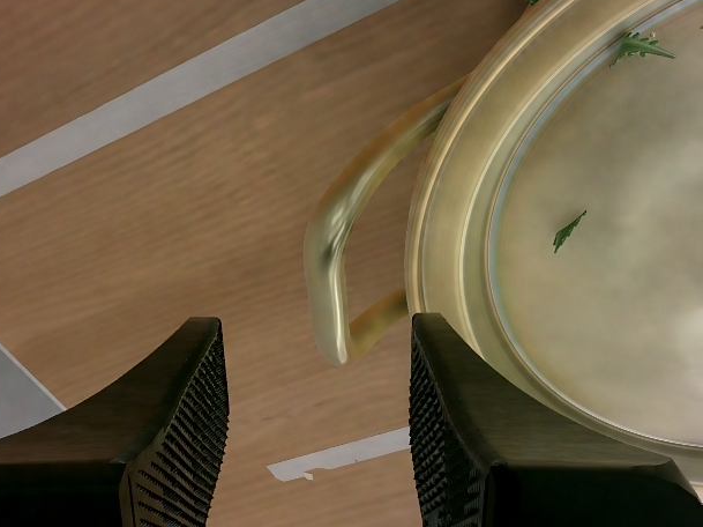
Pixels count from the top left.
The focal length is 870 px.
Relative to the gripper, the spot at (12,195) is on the left.
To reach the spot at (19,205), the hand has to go left.
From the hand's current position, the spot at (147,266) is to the left.
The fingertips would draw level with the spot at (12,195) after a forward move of 13.1cm.
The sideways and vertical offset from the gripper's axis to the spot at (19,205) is 10.1cm left and 1.5cm down.
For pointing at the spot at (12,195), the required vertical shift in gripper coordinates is down.
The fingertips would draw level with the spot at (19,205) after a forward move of 13.2cm.
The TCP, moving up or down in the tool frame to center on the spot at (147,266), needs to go 3.8cm down.
